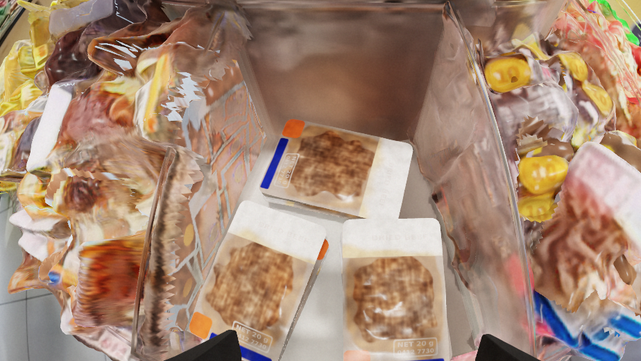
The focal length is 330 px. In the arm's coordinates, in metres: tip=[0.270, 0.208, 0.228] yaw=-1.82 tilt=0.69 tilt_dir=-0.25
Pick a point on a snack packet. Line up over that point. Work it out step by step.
Snack packet: pixel (413, 306)
Where the gripper would land: (356, 343)
Gap right in the picture: about 0.042 m
Gap up in the picture: about 0.028 m
Picture right, in the arm's axes = (cos(yaw), sin(yaw)) = (cos(-1.82), sin(-1.82)) = (-0.247, -0.969)
Picture up, in the arm's axes = (-sin(yaw), cos(yaw)) = (0.969, -0.247)
Move = gap right * picture right + gap up * picture up = 0.042 * (-0.247, -0.969) + 0.028 * (0.969, -0.247) = (0.017, -0.048) m
Goal = tip + move = (0.270, 0.208) + (0.017, -0.048) = (0.287, 0.160) m
Length of the move = sqrt(0.017^2 + (-0.048)^2) = 0.051 m
Lined up before moving (within 0.02 m)? 0.051 >= 0.02, so no
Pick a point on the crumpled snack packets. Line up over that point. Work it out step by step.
Crumpled snack packets: pixel (127, 107)
Where the gripper would land: (356, 343)
Gap right in the picture: about -0.139 m
Gap up in the picture: about 0.119 m
Picture right, in the arm's axes = (cos(yaw), sin(yaw)) = (cos(-1.82), sin(-1.82)) = (-0.247, -0.969)
Picture up, in the arm's axes = (-sin(yaw), cos(yaw)) = (0.969, -0.247)
Move = gap right * picture right + gap up * picture up = -0.139 * (-0.247, -0.969) + 0.119 * (0.969, -0.247) = (0.150, 0.105) m
Goal = tip + move = (0.270, 0.208) + (0.150, 0.105) = (0.420, 0.313) m
Length of the move = sqrt(0.150^2 + 0.105^2) = 0.183 m
Lined up before moving (within 0.02 m)? 0.183 >= 0.02, so no
